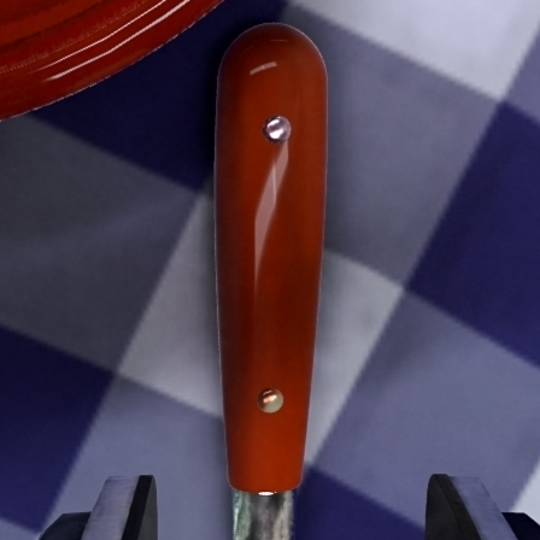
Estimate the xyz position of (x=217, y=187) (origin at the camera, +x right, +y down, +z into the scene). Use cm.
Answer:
(-1.0, -1.5, 15.6)

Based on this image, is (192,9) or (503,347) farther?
(503,347)

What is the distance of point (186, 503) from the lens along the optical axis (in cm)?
17.9

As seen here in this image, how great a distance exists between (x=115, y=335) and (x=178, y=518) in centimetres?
4.2

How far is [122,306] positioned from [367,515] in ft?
0.220

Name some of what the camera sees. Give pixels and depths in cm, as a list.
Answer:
- red handled spoon (281, 183): 15.4 cm

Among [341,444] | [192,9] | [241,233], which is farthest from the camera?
[341,444]

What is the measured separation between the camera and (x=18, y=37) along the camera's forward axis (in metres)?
0.113

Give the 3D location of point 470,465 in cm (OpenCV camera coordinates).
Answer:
(4.1, 4.1, 17.9)

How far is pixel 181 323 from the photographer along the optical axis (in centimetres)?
17.1

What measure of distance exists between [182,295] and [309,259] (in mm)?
28

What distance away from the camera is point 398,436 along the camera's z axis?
177mm

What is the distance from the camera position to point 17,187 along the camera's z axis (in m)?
0.165

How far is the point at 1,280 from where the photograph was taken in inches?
6.65

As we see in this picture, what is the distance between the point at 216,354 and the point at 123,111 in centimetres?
5.1

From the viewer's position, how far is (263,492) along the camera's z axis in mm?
168

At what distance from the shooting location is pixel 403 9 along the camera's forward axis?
0.160m
